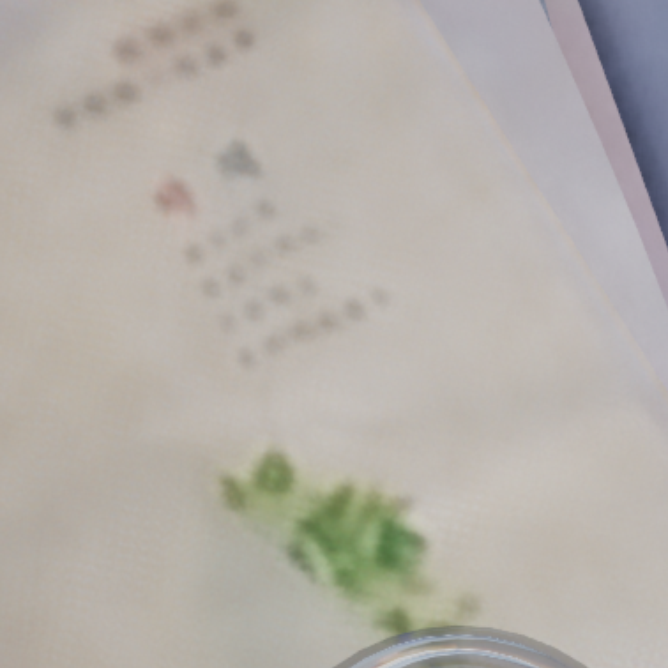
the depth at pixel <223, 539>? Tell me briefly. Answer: 7.6 in or so.
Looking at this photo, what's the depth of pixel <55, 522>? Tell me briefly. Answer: About 7.9 in.
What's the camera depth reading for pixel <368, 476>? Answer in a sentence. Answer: The depth is 7.4 in.
